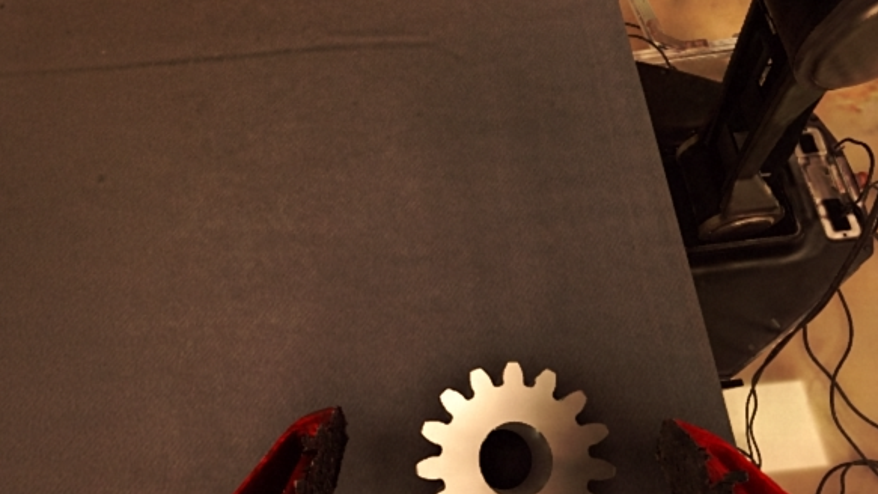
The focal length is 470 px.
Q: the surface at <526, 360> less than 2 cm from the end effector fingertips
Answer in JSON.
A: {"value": false}
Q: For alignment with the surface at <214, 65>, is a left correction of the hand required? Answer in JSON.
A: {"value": true}
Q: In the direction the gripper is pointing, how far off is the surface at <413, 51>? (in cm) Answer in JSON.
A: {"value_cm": 10.4}
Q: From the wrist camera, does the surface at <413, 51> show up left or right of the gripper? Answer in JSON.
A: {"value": "left"}
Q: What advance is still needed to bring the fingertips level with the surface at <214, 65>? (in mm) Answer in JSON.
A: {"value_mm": 98}
